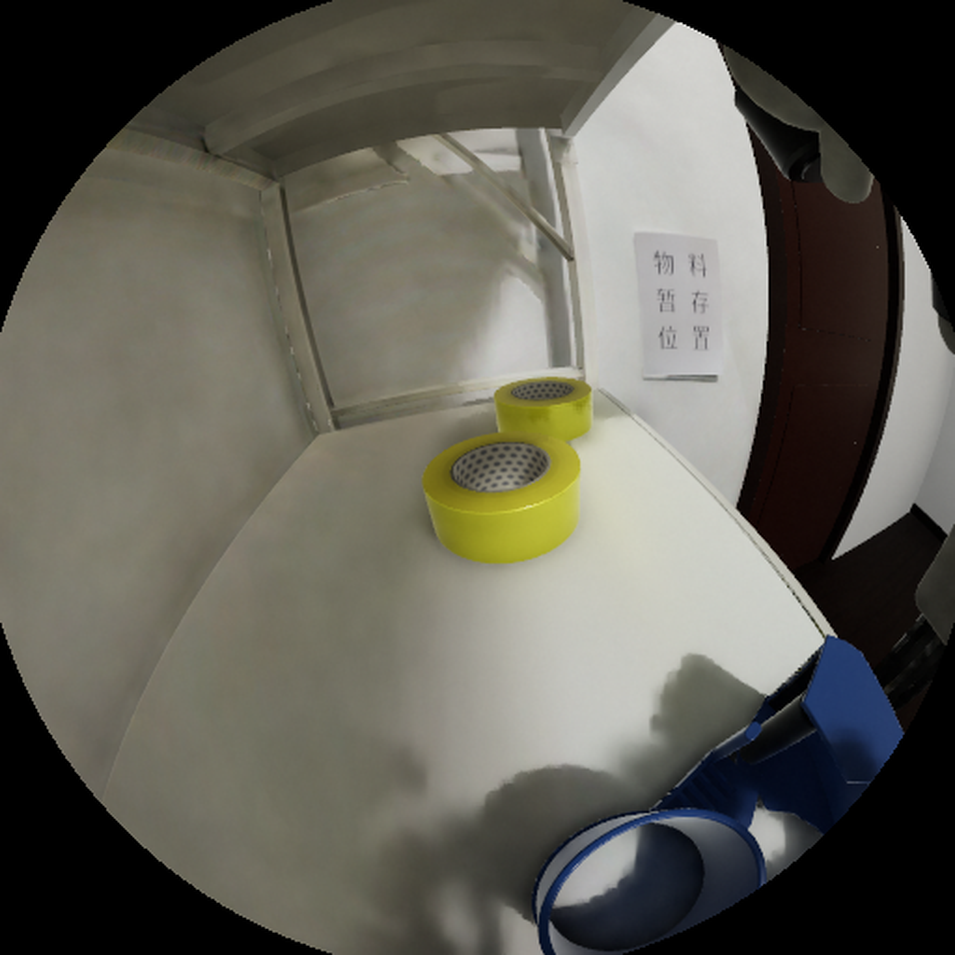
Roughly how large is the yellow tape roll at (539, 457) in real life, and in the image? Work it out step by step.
Physical size: about 11.3 cm
Edges: (425, 497), (580, 497)
Size in pixels = 580 - 425 = 155 px
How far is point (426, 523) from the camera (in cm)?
30.0
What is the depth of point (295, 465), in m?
0.466
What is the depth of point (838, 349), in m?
0.601
